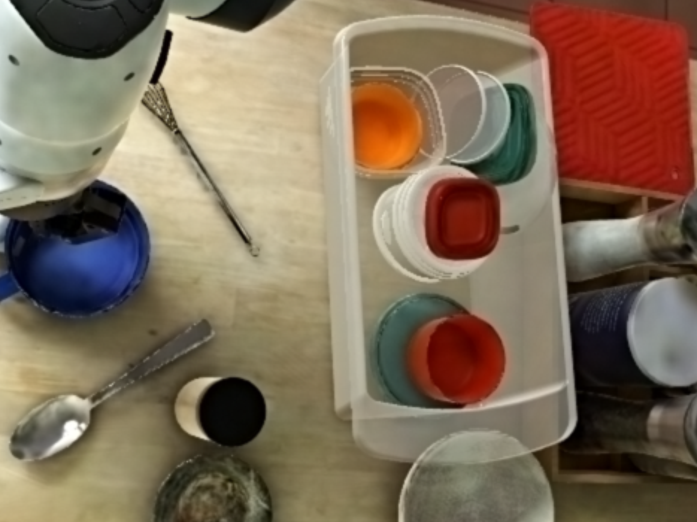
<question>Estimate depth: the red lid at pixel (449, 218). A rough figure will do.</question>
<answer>30 in.</answer>
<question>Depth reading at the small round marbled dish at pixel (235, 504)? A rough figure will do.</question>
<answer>That's 30 in.</answer>
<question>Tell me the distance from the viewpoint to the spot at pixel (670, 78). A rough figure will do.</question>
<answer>I'd say 38 in.</answer>
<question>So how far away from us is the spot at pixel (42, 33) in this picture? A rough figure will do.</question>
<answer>14 in.</answer>
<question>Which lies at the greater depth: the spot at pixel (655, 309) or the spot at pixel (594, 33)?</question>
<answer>I'd go with the spot at pixel (594, 33).</answer>
